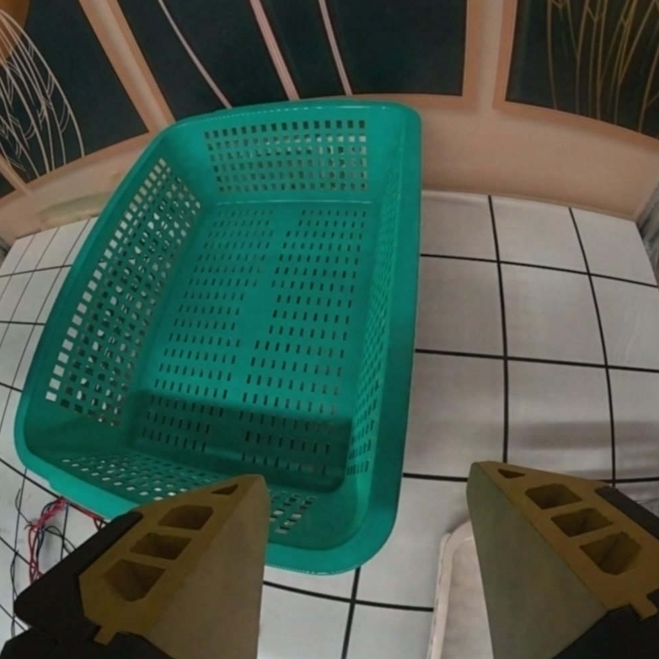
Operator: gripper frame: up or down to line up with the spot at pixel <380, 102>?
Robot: Up.
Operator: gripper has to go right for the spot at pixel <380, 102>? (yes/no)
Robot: Yes.
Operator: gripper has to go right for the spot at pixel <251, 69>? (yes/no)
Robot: No.
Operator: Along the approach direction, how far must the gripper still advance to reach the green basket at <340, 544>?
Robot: Around 2.0 centimetres.
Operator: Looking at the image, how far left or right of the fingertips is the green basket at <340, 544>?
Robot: 0.9 centimetres to the left.
